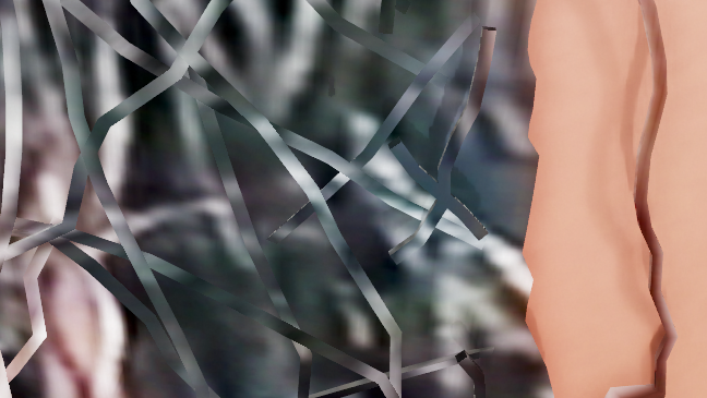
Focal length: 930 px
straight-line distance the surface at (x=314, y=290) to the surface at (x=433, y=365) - 0.018 m.
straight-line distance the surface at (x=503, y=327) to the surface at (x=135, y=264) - 0.046 m.
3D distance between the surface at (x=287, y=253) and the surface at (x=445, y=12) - 0.032 m.
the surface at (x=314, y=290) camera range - 0.107 m.
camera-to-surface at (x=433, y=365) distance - 0.112 m.
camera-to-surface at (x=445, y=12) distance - 0.094 m.
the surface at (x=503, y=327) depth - 0.114 m.
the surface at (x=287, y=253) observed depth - 0.104 m.
